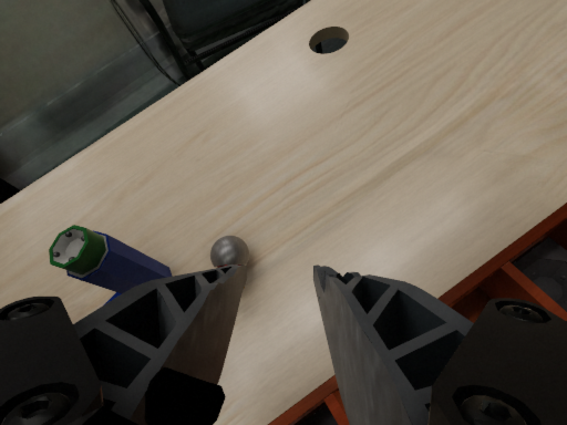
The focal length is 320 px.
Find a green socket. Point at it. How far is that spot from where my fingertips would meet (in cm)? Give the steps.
Where the fingertips would meet: pixel (280, 271), depth ≈ 10.7 cm
Green socket: pixel (89, 247), depth ≈ 21.9 cm
Ahead = object depth - fingertip depth = 21.9 - 10.7 = 11.2 cm
Right of the fingertips ≈ -13.2 cm
Down from the fingertips ≈ 0.4 cm
Straight-line distance = √(ahead² + right² + down²) = √(11.2² + (-13.2)² + 0.4²) = 17.3 cm
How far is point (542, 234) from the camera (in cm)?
19.6
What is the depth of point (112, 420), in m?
0.014
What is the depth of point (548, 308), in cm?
17.9
